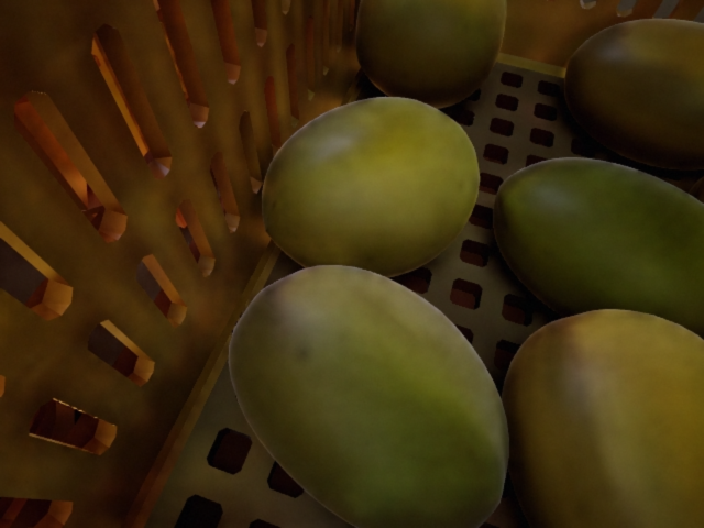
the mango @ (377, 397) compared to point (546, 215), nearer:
the mango @ (377, 397)
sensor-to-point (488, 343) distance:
15 cm
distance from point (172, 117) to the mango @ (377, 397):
7 cm
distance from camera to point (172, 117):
8 cm
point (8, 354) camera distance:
6 cm
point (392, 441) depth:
9 cm
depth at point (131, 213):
8 cm
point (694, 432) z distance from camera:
8 cm
